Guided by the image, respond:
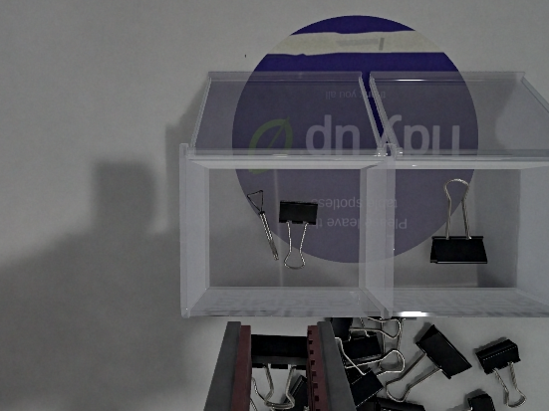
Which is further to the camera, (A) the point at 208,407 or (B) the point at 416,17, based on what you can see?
(B) the point at 416,17

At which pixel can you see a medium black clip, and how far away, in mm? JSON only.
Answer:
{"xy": [438, 347], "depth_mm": 216}

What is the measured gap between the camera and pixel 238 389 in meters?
0.11

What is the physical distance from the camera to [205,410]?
101mm

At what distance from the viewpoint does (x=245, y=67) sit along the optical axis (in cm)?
22.3

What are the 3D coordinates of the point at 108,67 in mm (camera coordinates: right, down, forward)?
(-86, -71, 223)

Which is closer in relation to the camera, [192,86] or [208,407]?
[208,407]

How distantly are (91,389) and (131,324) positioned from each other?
0.137 feet

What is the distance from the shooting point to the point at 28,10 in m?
0.22

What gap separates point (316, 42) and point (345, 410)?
0.18 m

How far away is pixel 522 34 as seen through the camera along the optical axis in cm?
22.1

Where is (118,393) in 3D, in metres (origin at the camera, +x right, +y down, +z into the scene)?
(-0.084, 0.101, 0.226)

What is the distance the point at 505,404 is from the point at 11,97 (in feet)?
1.00

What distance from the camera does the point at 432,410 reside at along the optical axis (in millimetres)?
225

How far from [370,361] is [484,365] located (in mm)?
59

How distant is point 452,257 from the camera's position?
21.1 centimetres

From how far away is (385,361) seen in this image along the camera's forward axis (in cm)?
22.4
